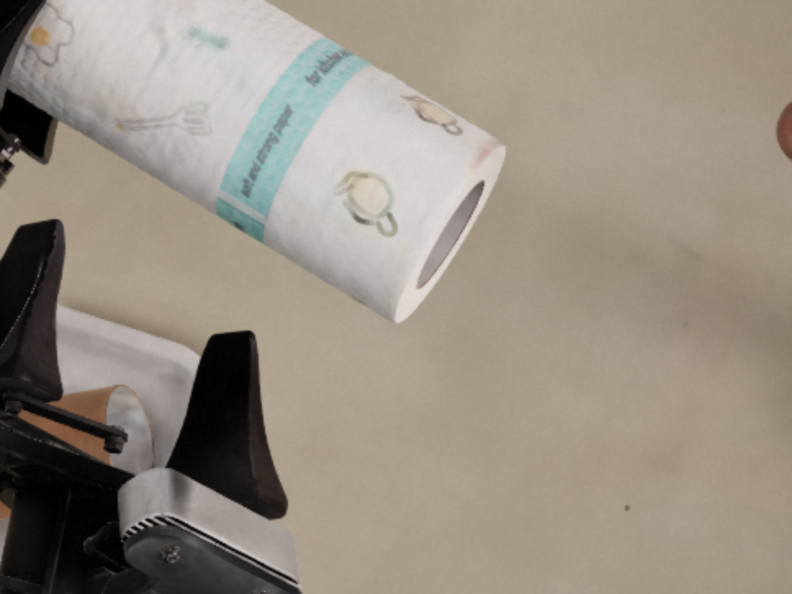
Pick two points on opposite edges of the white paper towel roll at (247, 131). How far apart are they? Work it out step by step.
Actual size ≈ 8.0 cm
Edge pixels: (202, 206), (310, 29)
Apparent size = sqrt((310 - 202)^2 + (206 - 29)^2) = 207 px
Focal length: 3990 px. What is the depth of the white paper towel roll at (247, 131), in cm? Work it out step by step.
Depth = focal length * actual size / apparent size = 3990 * 8.0 / 207 = 154.2 cm
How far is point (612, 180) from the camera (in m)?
1.723
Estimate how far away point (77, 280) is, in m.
1.826
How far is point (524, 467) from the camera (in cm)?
169.5
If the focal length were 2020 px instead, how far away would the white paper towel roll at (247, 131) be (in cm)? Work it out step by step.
Depth = focal length * actual size / apparent size = 2020 * 8.0 / 207 = 78.1 cm
